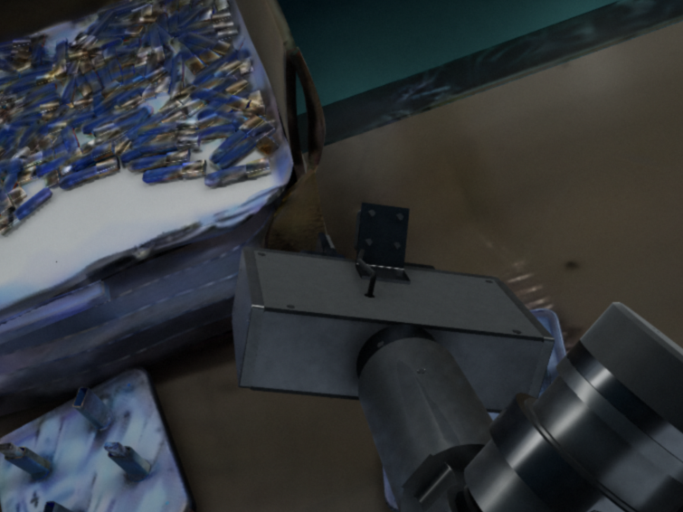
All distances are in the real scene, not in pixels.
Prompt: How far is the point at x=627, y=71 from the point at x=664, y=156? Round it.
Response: Roughly 11 centimetres

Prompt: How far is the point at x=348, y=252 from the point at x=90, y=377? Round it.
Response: Roughly 25 centimetres

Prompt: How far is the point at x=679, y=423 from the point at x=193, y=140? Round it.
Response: Roughly 49 centimetres

